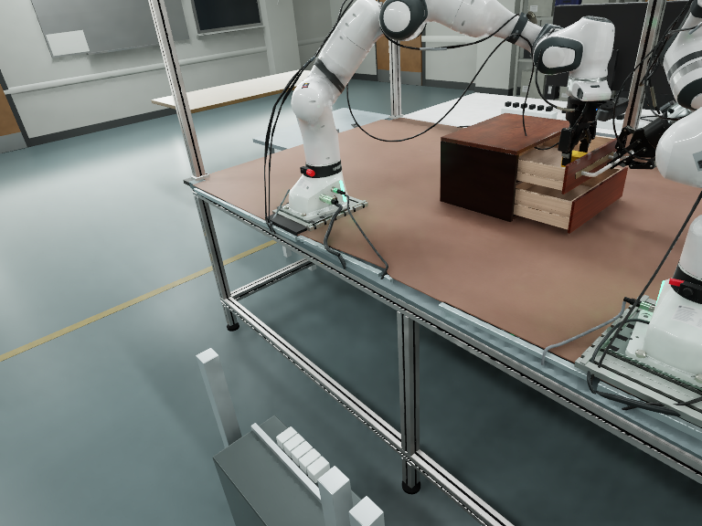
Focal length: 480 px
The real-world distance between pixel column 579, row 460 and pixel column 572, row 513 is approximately 0.6 feet.
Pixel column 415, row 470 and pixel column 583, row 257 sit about 2.6 feet from each other.
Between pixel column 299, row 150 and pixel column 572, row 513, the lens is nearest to pixel column 572, row 513.
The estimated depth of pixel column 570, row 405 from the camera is 2.8 feet.
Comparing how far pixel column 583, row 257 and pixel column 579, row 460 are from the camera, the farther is pixel column 579, row 460.
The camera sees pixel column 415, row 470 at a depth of 4.8 feet.
